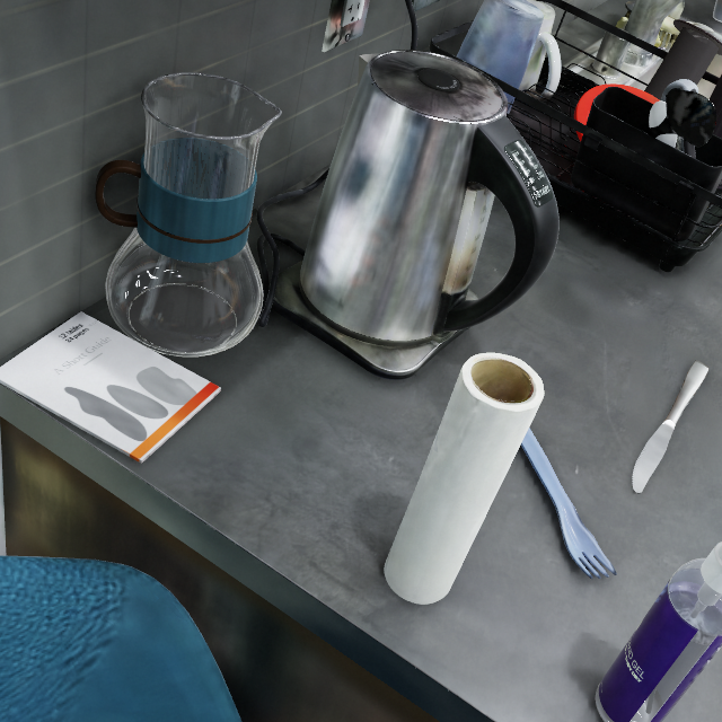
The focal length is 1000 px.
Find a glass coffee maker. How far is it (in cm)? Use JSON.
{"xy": [199, 296], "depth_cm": 79.9}
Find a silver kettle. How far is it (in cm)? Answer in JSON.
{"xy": [412, 159], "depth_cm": 78.5}
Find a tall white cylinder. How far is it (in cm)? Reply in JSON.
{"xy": [470, 461], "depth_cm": 61.8}
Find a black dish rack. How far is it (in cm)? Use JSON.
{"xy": [720, 202], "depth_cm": 103.3}
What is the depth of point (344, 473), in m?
0.794
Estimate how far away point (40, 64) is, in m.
0.668
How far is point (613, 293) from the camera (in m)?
1.079
